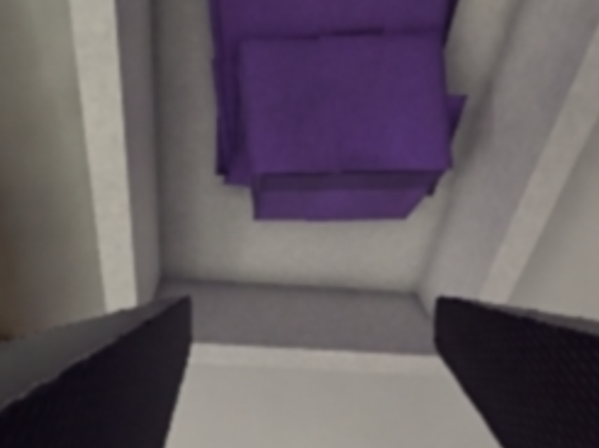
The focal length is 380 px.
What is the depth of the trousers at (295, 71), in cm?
24.7
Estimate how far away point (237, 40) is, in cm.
25.2
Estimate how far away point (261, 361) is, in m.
0.298
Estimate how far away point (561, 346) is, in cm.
5.4
